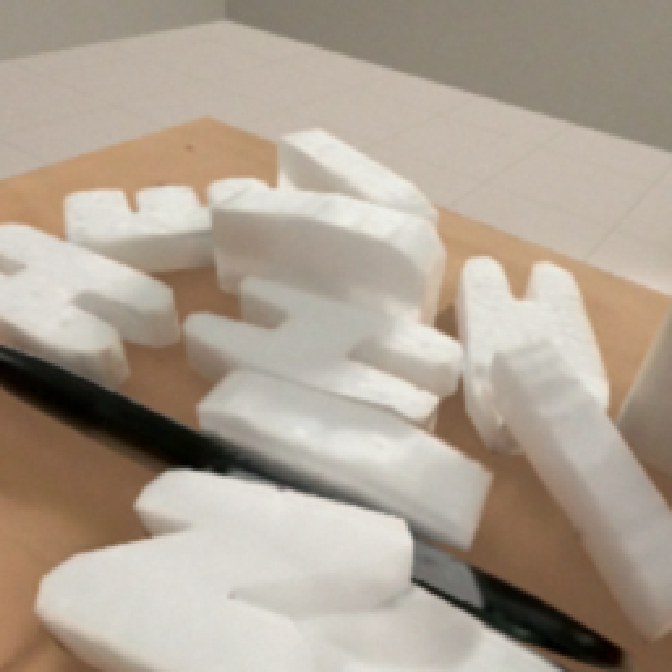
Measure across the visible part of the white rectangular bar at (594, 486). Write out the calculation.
Real size ≈ 1.8 cm
Endpoints: (559, 510), (635, 459)
Apparent size = √((635 - 559)² + (510 - 459)²) = 92 px
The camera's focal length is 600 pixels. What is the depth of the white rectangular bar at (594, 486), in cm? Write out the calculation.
Distance from the camera = focal length · real size / apparent size = 600 · 1.8 / 92 = 11.7 cm
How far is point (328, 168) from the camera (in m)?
0.174
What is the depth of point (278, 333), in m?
0.147
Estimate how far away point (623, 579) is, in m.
0.110
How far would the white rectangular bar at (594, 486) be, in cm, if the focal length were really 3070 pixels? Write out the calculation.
Distance from the camera = focal length · real size / apparent size = 3070 · 1.8 / 92 = 60.1 cm
